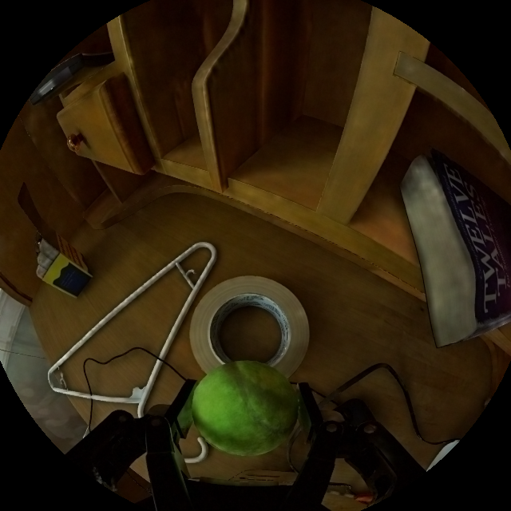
Give the vertical distance between the gripper's pointing direction and the black power cord at (356,377) in the hand-mounted camera view. In m, please. Format: JSON Positive means up.
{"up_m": -0.042}
State the up/down offset of the white clothes hanger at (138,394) from the gripper's pointing line in the gripper's frame. In m, please. Format: JSON Use signs: + is up.
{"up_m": -0.090}
How far would the fingers have to move in a straight line to touch the yellow crayon box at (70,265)? In m, please. Format: JSON
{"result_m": 0.303}
what sideways move puts the gripper in line with the white clothes hanger? In m, please. Format: JSON Count right as positive.
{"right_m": -0.143}
My fingers vs the black power cord at (356,377): how far apart, left to right? In m, please. Format: JSON Use signs: + is right.
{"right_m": 0.113}
